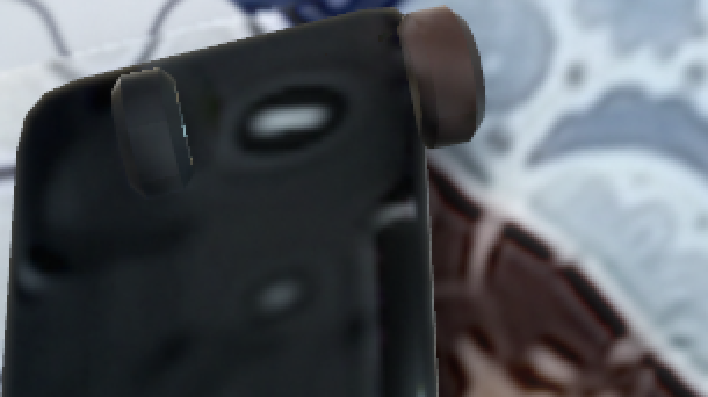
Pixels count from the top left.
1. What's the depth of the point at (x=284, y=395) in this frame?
5.3 inches
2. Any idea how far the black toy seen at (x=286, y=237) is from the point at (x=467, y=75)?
1.4 inches
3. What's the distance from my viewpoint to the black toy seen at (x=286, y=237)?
5.4 inches
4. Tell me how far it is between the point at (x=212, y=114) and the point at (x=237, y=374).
1.6 inches
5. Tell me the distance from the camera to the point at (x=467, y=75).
5.4 inches
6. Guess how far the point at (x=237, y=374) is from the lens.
5.3 inches
